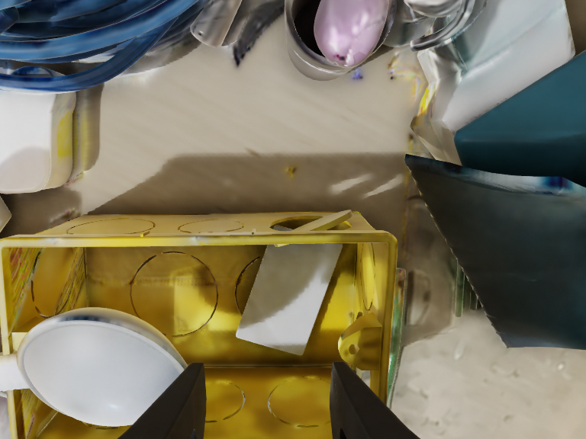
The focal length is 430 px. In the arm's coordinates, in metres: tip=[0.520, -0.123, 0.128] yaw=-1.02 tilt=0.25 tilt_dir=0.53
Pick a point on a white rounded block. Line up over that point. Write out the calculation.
White rounded block: at (40, 142)
Where the gripper would land: (267, 314)
Offset right in the picture: about -0.072 m
Offset up in the picture: about 0.059 m
Picture right, in the arm's axes = (cos(yaw), sin(yaw)) = (cos(-1.02), sin(-1.02)) = (0.523, -0.852)
Picture up, in the arm's axes = (-sin(yaw), cos(yaw)) = (0.852, 0.523)
Move = offset right * picture right + offset up * picture up = -0.072 * (0.523, -0.852) + 0.059 * (0.852, 0.523) = (0.013, 0.092) m
Goal = tip + move = (0.520, -0.123) + (0.013, 0.092) = (0.533, -0.031) m
Length of the move = sqrt(0.013^2 + 0.092^2) = 0.093 m
Lined up before the move (within 0.02 m)? 0.093 >= 0.02, so no
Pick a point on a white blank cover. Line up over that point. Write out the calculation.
White blank cover: at (279, 299)
Where the gripper would land: (267, 314)
Offset right in the picture: about 0.005 m
Offset up in the picture: about 0.005 m
Picture right, in the arm's axes = (cos(yaw), sin(yaw)) = (cos(-1.02), sin(-1.02)) = (0.523, -0.852)
Picture up, in the arm's axes = (-sin(yaw), cos(yaw)) = (0.852, 0.523)
Move = offset right * picture right + offset up * picture up = 0.005 * (0.523, -0.852) + 0.005 * (0.852, 0.523) = (0.007, -0.002) m
Goal = tip + move = (0.520, -0.123) + (0.007, -0.002) = (0.527, -0.125) m
Length of the move = sqrt(0.007^2 + (-0.002)^2) = 0.007 m
Lined up before the move (within 0.02 m)? 0.007 < 0.02, so yes
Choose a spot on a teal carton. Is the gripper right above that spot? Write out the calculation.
Teal carton: at (539, 134)
Where the gripper would land: (267, 314)
Offset right in the picture: about 0.068 m
Offset up in the picture: about 0.061 m
Picture right, in the arm's axes = (cos(yaw), sin(yaw)) = (cos(-1.02), sin(-1.02)) = (0.523, -0.852)
Picture up, in the arm's axes = (-sin(yaw), cos(yaw)) = (0.852, 0.523)
Move = offset right * picture right + offset up * picture up = 0.068 * (0.523, -0.852) + 0.061 * (0.852, 0.523) = (0.088, -0.026) m
Goal = tip + move = (0.520, -0.123) + (0.088, -0.026) = (0.608, -0.149) m
Length of the move = sqrt(0.088^2 + (-0.026)^2) = 0.092 m
Lined up (within 0.02 m)? 0.092 >= 0.02, so no
